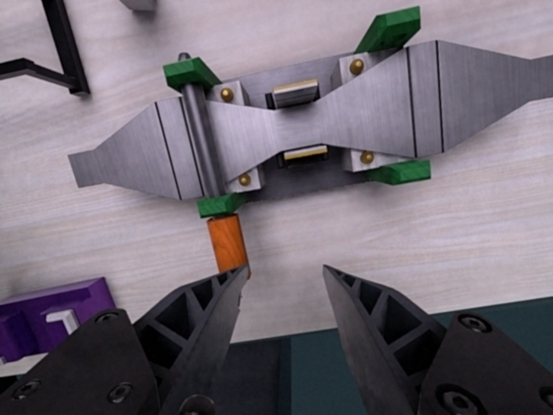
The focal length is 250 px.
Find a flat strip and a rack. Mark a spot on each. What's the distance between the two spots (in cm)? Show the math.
Flat strip: pixel (454, 84), depth ≈ 12.6 cm
Rack: pixel (75, 82), depth ≈ 17.1 cm
Offset in the image plane ≈ 23.2 cm
Depth offset = 17.1 - 12.6 = 4.5 cm
Total distance = sqrt(offset in the image plane^2 + depth offset^2) = sqrt(23.2^2 + 4.5^2) = 23.6 cm
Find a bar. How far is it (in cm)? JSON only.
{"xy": [208, 175], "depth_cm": 13.1}
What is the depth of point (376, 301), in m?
0.083
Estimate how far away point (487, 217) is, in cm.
18.2
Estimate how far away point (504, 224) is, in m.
0.183
